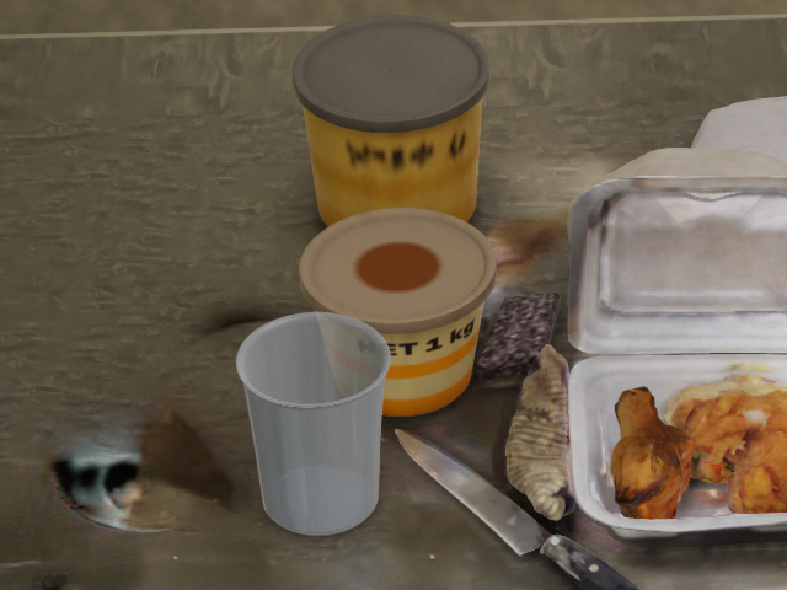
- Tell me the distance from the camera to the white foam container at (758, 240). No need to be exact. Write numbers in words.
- Two hundred sixty centimetres.
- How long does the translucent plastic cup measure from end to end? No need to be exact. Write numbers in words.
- Sixteen centimetres.
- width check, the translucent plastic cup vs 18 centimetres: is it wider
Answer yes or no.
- No.
